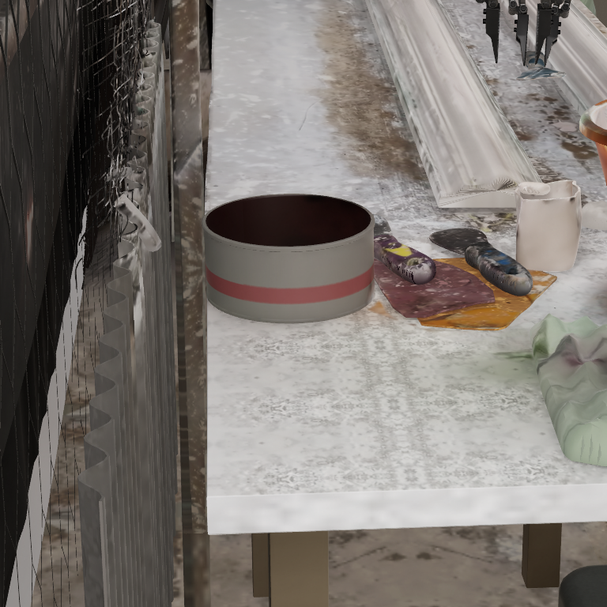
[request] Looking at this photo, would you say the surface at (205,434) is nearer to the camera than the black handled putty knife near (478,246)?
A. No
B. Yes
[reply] A
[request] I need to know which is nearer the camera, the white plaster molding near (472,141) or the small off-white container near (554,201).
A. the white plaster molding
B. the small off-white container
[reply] B
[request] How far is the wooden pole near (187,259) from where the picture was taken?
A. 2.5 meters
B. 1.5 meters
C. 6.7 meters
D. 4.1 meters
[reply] A
